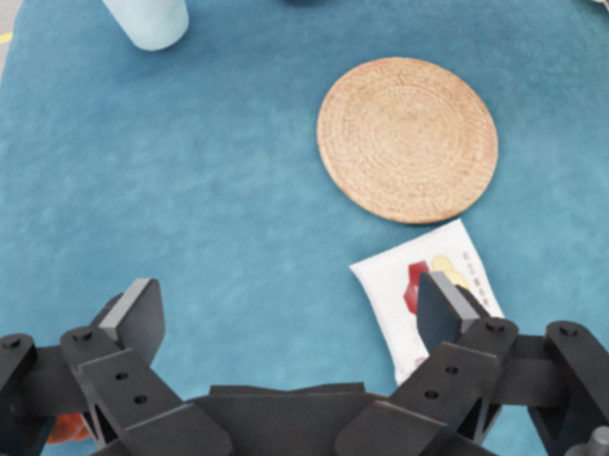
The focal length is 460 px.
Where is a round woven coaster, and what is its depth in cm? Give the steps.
Location: (386, 125)
Opposite edges: (324, 99), (489, 181)
Size in pixels = sqrt((489 - 324)**2 + (181 - 99)**2) = 184 px
Actual size ~ 15.5 cm
Depth = focal length * actual size / size in pixels = 460 * 15.5 / 184 = 38.8 cm
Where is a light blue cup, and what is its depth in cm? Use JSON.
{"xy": [164, 24], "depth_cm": 39.4}
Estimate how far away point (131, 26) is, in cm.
38.4
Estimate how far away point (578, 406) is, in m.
0.075
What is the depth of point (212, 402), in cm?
8.2
